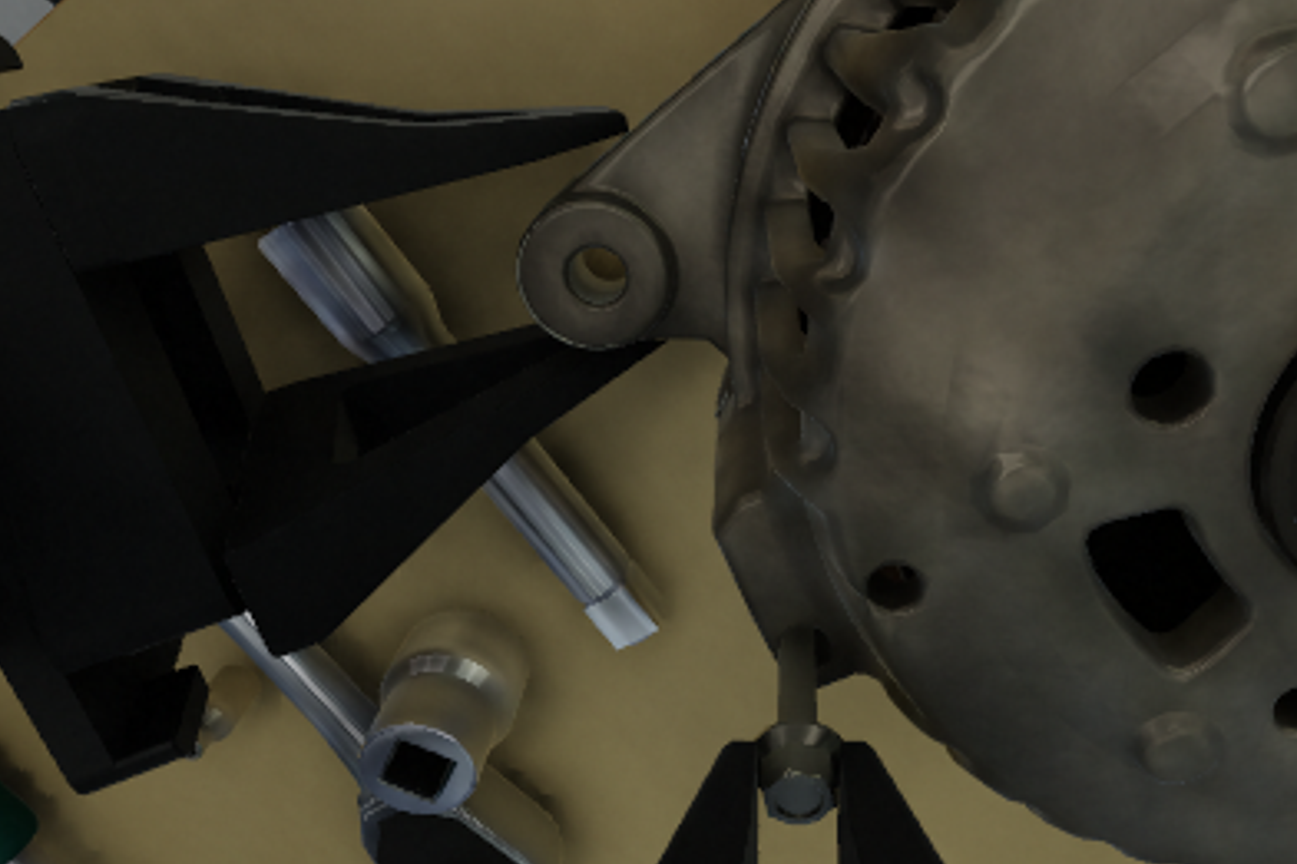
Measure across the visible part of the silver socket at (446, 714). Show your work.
Actual size ≈ 3.2 cm
Edges: (381, 682), (499, 741)
Apparent size = √((499 − 381)² + (741 − 682)²) = 132 px
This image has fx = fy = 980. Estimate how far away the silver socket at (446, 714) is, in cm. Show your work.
Distance = focal length × actual size / apparent size = 980 × 3.2 / 132 = 23.8 cm
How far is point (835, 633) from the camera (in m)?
0.113
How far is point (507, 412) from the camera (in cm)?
15.4
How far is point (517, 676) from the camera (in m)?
0.245
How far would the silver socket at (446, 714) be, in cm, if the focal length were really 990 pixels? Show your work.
Distance = focal length × actual size / apparent size = 990 × 3.2 / 132 = 24.0 cm
